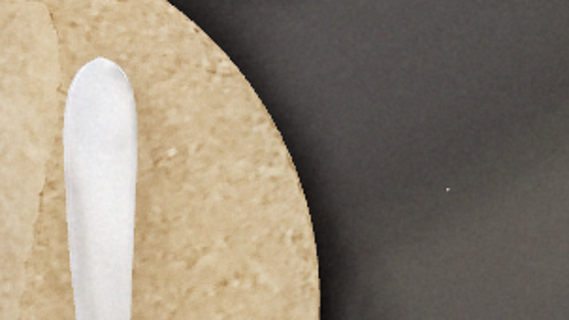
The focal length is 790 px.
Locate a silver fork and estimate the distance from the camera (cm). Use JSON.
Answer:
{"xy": [106, 243], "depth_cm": 14.4}

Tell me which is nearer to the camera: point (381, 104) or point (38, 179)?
point (38, 179)

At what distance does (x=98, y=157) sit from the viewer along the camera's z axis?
0.491 ft

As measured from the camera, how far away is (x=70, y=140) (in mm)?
151

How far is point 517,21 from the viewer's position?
8.68 inches

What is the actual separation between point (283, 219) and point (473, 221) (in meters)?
0.053

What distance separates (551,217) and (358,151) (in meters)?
0.054

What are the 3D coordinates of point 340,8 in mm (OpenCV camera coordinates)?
(14, -39, 213)

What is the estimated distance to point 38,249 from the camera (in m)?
0.189

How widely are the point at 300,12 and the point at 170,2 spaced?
34mm

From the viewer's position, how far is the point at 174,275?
194 millimetres

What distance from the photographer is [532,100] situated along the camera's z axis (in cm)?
22.1

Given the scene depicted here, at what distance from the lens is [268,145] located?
0.199m

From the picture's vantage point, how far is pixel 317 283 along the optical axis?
20.0 cm

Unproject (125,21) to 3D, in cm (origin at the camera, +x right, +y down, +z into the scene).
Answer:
(-3.9, -3.4, 19.4)

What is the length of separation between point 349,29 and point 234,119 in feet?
0.134

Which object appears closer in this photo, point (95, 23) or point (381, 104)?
point (95, 23)
